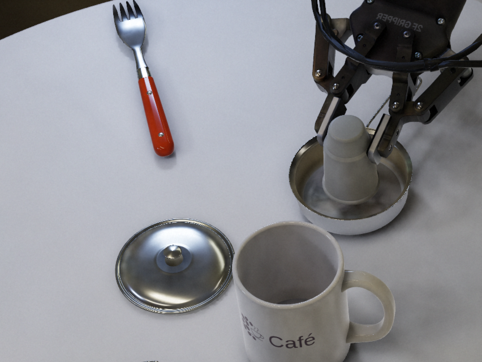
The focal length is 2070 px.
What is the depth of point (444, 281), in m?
1.612
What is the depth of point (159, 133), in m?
1.728
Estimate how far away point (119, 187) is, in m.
1.713
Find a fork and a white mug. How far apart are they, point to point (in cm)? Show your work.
Fork: at (156, 113), depth ≈ 174.5 cm
White mug: at (298, 310), depth ≈ 149.4 cm
Offset across the image ≈ 18.8 cm
Depth offset = 174.5 − 149.4 = 25.1 cm
Distance = √(offset across the image² + depth offset²) = √(18.8² + 25.1²) = 31.4 cm
